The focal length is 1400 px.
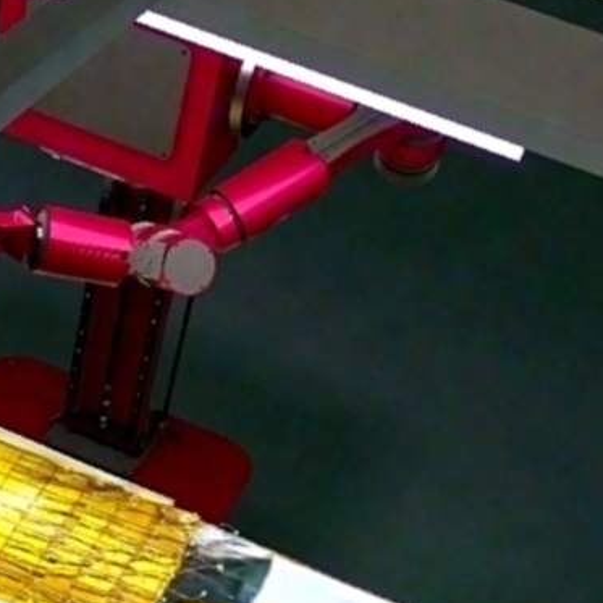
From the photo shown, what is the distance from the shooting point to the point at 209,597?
5.794ft

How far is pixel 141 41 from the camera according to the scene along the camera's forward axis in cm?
174.5

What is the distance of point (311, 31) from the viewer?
1.12m

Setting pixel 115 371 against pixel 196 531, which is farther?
pixel 115 371

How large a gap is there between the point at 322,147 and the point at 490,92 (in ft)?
1.84

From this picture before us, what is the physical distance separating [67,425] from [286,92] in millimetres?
976

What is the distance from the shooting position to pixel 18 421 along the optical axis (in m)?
2.52

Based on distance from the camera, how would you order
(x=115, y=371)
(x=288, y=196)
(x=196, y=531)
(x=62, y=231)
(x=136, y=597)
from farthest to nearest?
(x=115, y=371)
(x=196, y=531)
(x=136, y=597)
(x=288, y=196)
(x=62, y=231)

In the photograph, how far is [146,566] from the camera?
178.1 cm

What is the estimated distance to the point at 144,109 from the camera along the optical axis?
70.63 inches

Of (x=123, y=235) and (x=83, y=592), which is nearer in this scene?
(x=123, y=235)

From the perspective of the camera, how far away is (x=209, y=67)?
1737 mm

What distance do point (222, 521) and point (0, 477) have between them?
660 mm

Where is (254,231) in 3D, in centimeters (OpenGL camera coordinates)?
(-5.4, 8.1, -162.3)

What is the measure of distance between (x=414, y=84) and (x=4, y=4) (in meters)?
0.85

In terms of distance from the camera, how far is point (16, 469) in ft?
6.12

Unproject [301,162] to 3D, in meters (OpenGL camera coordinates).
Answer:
(0.000, 0.162, -1.633)
